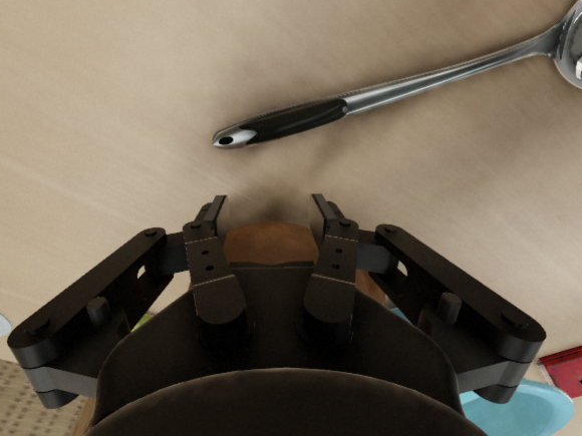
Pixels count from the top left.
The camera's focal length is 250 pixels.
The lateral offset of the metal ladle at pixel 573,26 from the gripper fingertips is 17.9 centimetres to the right.
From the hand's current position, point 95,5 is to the left.
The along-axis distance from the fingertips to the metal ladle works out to 3.1 centimetres.
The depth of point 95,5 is 14.0 centimetres.
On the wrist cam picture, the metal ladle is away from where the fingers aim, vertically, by 10.5 centimetres up.
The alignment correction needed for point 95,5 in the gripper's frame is 9.9 centimetres to the left and 11.5 centimetres up.
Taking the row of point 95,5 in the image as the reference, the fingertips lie below it.
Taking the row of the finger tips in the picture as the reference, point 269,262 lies below it.
